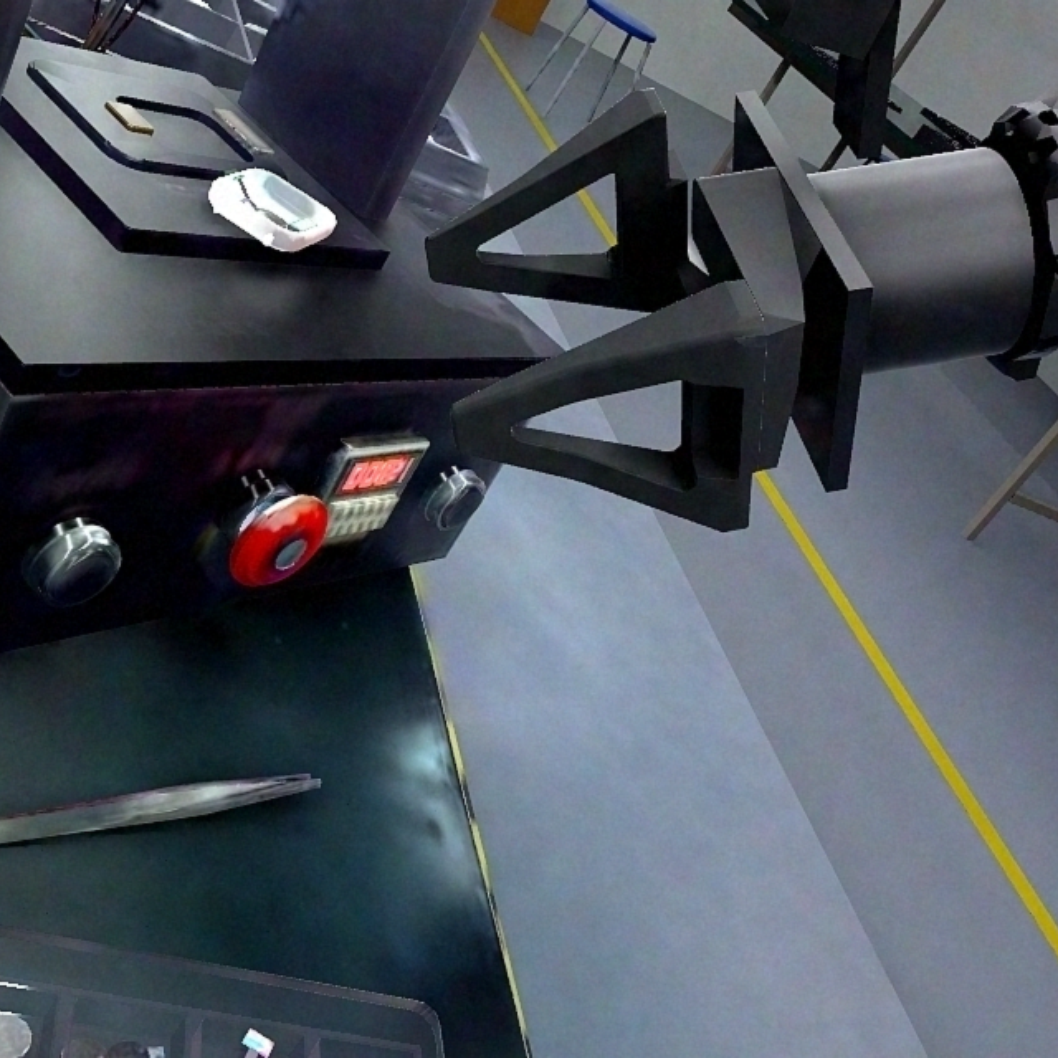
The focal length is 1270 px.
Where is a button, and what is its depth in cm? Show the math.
Pixel: (86, 566)
Edge pixels: (52, 598), (112, 554)
Size in the image = sqrt((112 - 52)^2 + (598 - 554)^2) = 74 px
Actual size ≈ 2.3 cm
Distance = focal length * actual size / size in the image = 1270 * 2.3 / 74 = 39.5 cm
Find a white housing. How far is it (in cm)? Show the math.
Pixel: (242, 194)
Edge pixels: (220, 177), (318, 241)
Size in the image = sqrt((318 - 220)^2 + (241 - 177)^2) = 117 px
Actual size ≈ 4.2 cm
Distance = focal length * actual size / size in the image = 1270 * 4.2 / 117 = 45.6 cm
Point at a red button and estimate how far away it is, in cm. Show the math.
Pixel: (280, 546)
Edge pixels: (238, 581), (320, 500)
Size in the image = sqrt((320 - 238)^2 + (581 - 500)^2) = 115 px
Actual size ≈ 4.1 cm
Distance = focal length * actual size / size in the image = 1270 * 4.1 / 115 = 45.3 cm
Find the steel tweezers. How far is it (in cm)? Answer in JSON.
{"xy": [124, 809], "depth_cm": 39.2}
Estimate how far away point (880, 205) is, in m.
0.330
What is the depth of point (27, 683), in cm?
42.3
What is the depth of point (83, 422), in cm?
37.7
